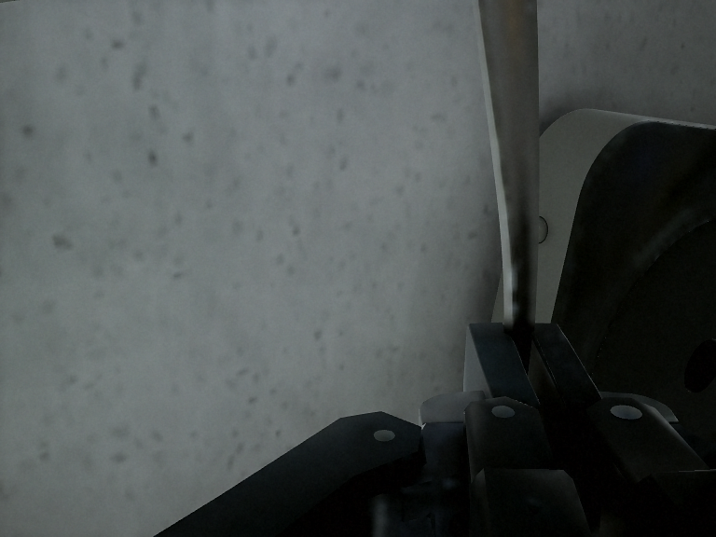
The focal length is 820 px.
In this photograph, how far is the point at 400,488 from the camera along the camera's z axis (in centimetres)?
11.3

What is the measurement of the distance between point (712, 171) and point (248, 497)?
235 millimetres

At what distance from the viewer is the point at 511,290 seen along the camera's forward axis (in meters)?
0.152

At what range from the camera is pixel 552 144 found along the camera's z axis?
0.878 ft

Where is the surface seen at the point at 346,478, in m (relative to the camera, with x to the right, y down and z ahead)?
(-0.001, 0.027, 0.105)

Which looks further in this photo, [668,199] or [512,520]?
[668,199]

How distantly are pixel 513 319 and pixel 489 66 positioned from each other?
47 millimetres

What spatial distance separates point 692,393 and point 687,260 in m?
0.061

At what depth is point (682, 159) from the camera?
272 mm

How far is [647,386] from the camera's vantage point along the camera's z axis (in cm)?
30.5

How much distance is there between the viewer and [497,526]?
8.9 centimetres

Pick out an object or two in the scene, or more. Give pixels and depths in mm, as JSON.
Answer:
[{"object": "silver utensil", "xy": [517, 157], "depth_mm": 145}]

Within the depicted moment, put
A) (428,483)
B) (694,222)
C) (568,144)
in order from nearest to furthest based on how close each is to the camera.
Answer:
(428,483)
(568,144)
(694,222)

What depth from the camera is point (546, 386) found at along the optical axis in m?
0.144

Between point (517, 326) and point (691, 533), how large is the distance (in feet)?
0.227

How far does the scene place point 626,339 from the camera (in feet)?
0.950

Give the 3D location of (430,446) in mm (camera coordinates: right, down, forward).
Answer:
(11, 27, 123)

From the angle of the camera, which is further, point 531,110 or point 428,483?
point 531,110
